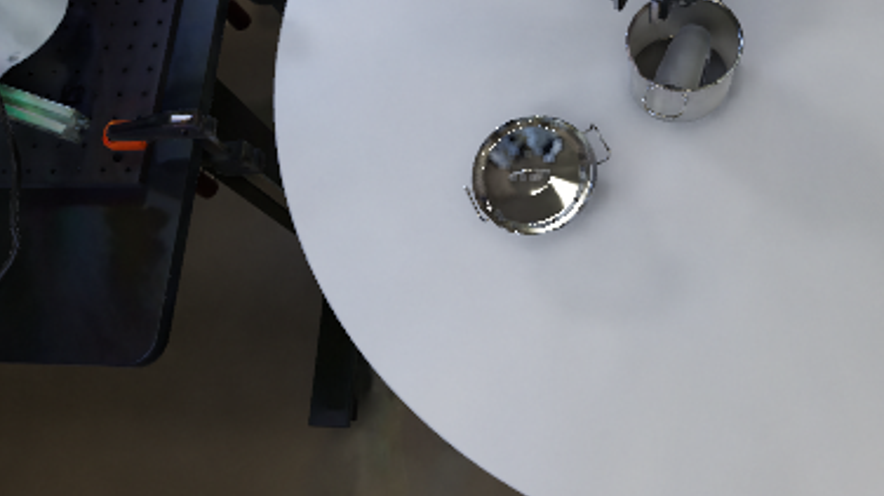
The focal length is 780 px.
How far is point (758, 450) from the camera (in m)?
0.589
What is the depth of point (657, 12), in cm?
61.6
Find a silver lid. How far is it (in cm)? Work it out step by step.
Position in the image: (544, 163)
Edges: (532, 115), (532, 235)
Size in pixels = 235 − 115 = 120 px
Actual size ≈ 10.1 cm
Distance from the camera = focal length × actual size ÷ size in pixels = 780 × 10.1 ÷ 120 = 65.7 cm
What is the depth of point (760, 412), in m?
0.598
